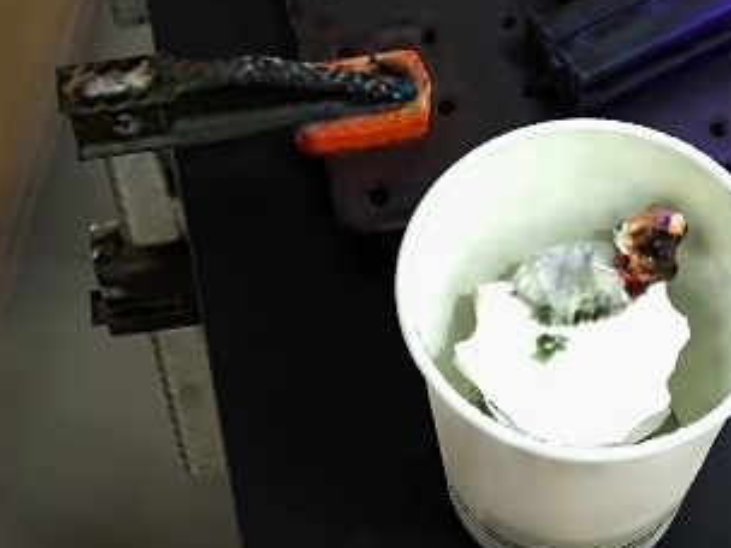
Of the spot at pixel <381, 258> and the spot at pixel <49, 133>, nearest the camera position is the spot at pixel <381, 258>.
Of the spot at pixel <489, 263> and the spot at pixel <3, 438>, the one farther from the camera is the spot at pixel <3, 438>.
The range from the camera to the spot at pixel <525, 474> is 44 centimetres.
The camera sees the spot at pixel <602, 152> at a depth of 47 centimetres.
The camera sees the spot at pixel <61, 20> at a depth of 147 centimetres.
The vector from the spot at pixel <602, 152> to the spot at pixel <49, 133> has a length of 105 centimetres.
